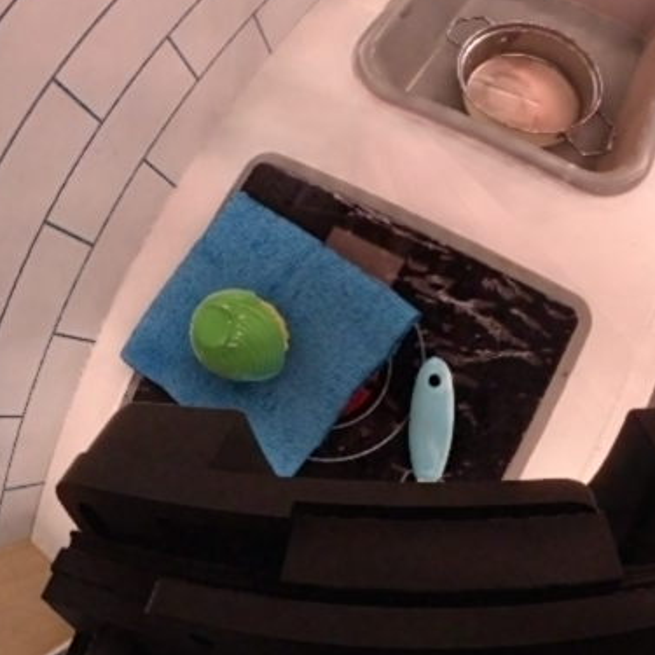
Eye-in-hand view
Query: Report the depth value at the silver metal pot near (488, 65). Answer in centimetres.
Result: The camera is 28.8 centimetres from the silver metal pot near (488, 65).
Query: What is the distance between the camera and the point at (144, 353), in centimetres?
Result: Depth: 22.5 centimetres.
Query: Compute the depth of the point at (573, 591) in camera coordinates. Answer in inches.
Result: Maybe 1.2 inches.
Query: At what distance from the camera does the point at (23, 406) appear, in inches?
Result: Around 8.4 inches.
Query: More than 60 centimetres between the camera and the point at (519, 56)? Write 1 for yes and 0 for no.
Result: 0
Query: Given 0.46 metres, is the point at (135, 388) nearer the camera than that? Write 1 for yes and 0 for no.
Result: 1
